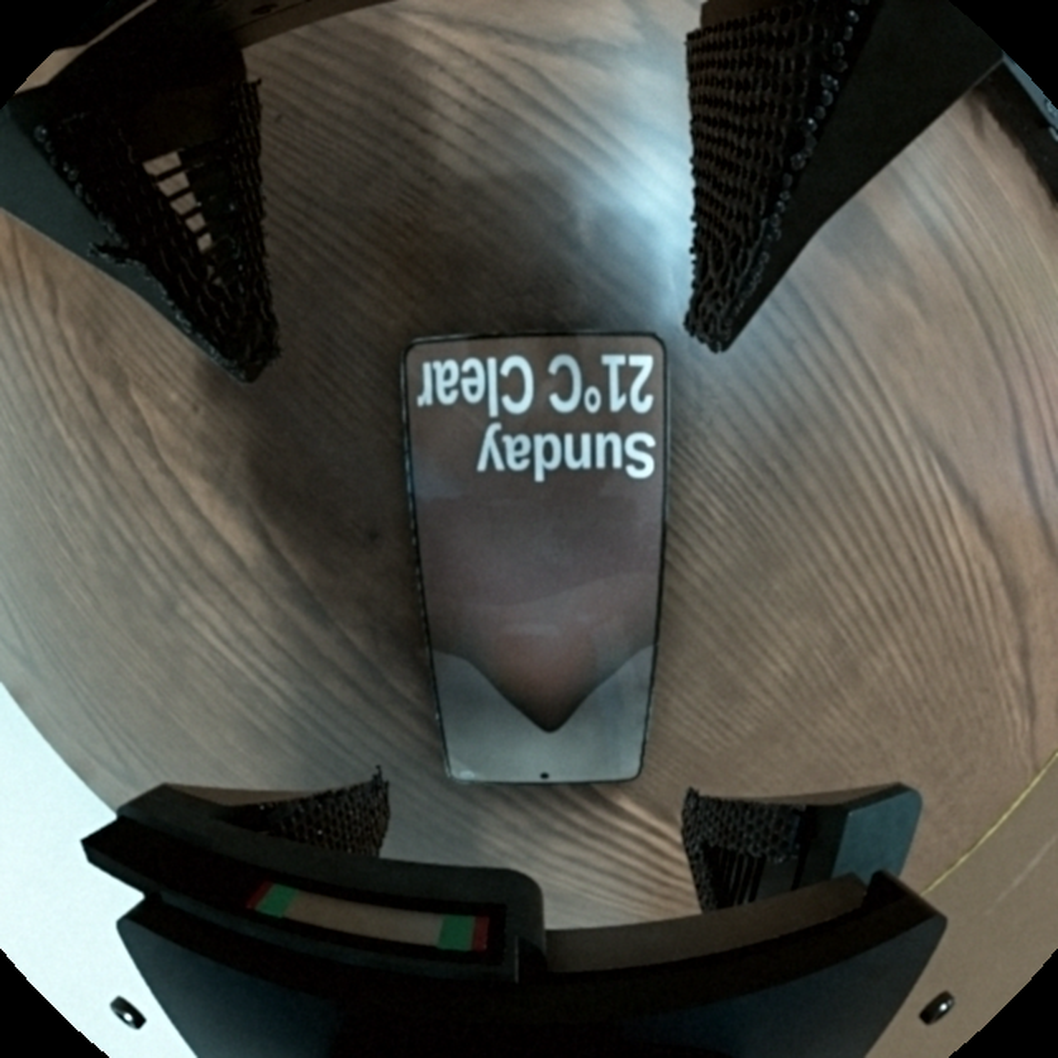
* **the phone grasp width:** 77 mm
* **the phone distance from lens:** 128 mm
